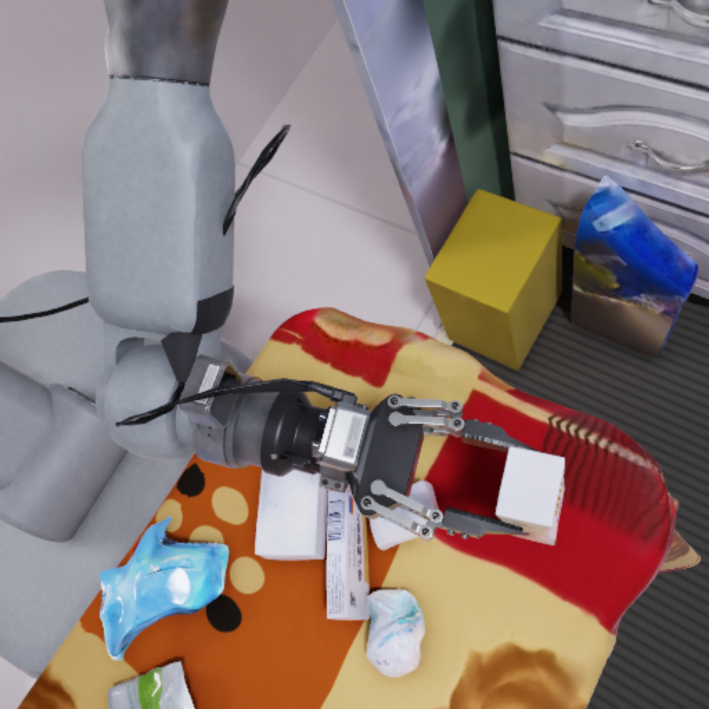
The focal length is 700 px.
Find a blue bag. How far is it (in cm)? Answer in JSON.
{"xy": [636, 279], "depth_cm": 97.5}
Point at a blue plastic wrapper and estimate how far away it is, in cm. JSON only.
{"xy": [186, 578], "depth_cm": 64.1}
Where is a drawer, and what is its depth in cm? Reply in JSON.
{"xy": [644, 141], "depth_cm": 85.7}
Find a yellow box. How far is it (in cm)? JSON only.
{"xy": [504, 237], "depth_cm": 103.2}
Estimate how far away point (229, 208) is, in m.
0.525
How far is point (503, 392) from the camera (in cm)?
66.4
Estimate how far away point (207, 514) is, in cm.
70.2
